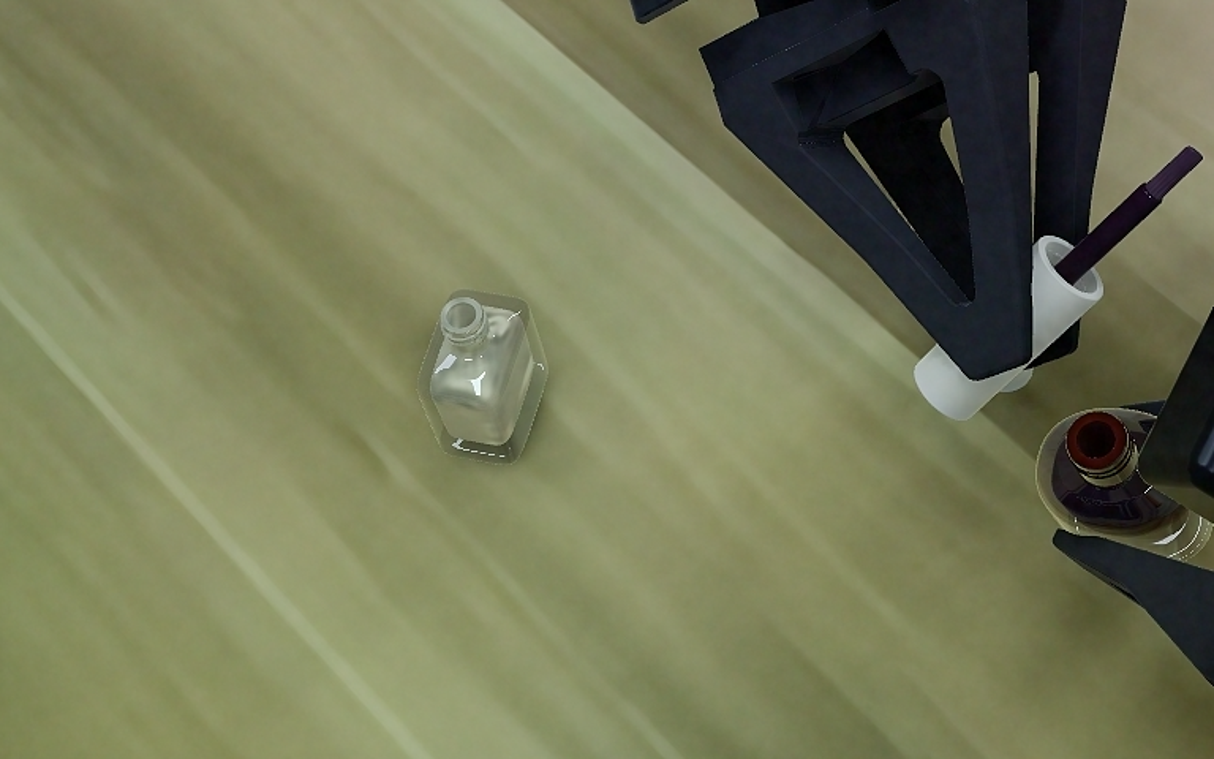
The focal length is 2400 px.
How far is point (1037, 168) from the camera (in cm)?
49.3
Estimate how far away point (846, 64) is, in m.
0.484
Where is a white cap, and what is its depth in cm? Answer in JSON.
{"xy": [1059, 282], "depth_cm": 47.3}
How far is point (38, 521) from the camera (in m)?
0.654
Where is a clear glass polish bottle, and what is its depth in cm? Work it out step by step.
Pixel: (487, 416)
Edge pixels: (456, 456), (509, 295)
Span in the image = sqrt((509 - 456)^2 + (456 - 295)^2) = 169 px
Physical span ≈ 4.7 cm
Depth = focal length * physical span / span in the image = 2400 * 4.7 / 169 = 66.7 cm
